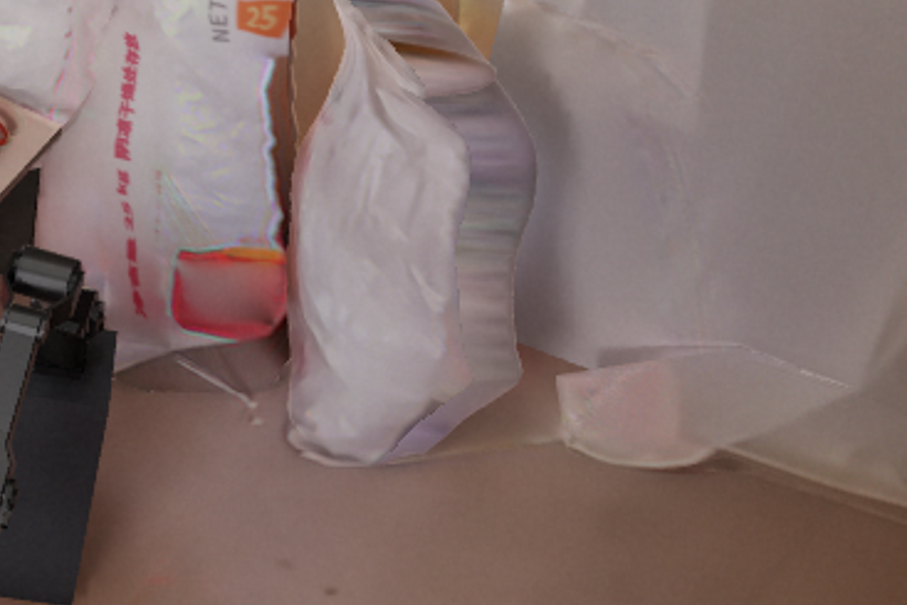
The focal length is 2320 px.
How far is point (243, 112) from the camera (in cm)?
333.0
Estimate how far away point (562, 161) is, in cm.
348.9
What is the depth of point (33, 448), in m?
3.021
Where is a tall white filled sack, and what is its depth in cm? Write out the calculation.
Location: (369, 260)
Opposite edges: (291, 215), (523, 233)
Span in pixels = sqrt((523 - 291)^2 + (233 - 215)^2) = 233 px
True span ≈ 33.9 cm
Distance = focal length * true span / span in pixels = 2320 * 33.9 / 233 = 337.5 cm
